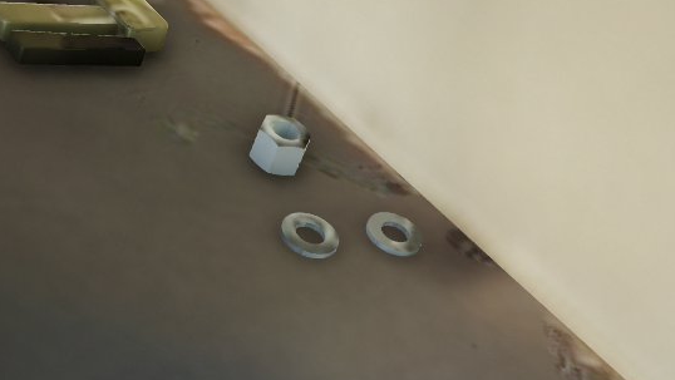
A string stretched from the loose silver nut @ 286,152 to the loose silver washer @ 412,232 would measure 59 mm.
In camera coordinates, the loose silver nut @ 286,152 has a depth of 518 mm.
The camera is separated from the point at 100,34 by 547 mm.
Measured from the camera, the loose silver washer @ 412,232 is 524 mm away.
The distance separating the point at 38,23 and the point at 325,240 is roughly 145 mm.
